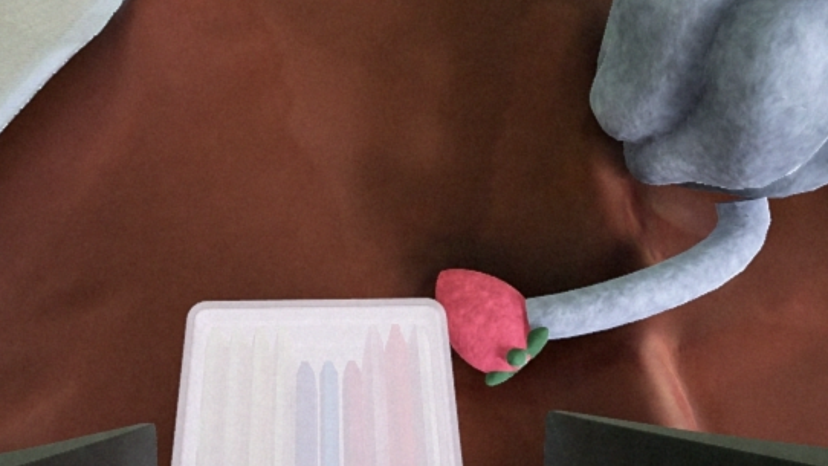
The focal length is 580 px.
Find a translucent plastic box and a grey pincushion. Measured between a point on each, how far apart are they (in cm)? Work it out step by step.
Translucent plastic box: pixel (320, 390), depth ≈ 11.4 cm
Grey pincushion: pixel (715, 43), depth ≈ 12.6 cm
Gap in the image plane ≈ 11.1 cm
Depth gap = 12.6 - 11.4 = 1.2 cm
Straight-line distance = √(gap in the image plane² + depth gap²) = √(11.1² + 1.2²) = 11.2 cm
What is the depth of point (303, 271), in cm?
16.4
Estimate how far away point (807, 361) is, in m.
0.150
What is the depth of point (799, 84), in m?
0.115
